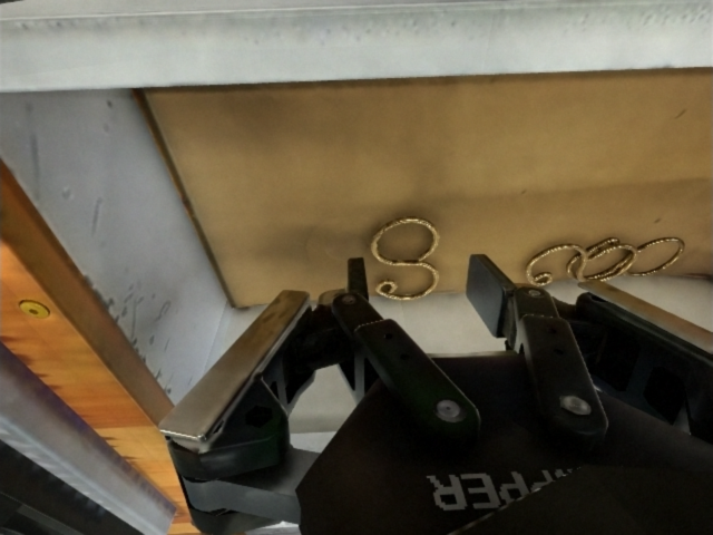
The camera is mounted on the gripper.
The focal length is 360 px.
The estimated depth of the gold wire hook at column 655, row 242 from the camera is 21.7cm.
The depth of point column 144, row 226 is 13.6cm.
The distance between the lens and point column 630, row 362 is 11.1cm.
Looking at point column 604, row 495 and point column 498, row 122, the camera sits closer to point column 604, row 495.
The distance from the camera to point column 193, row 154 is 15.2cm.
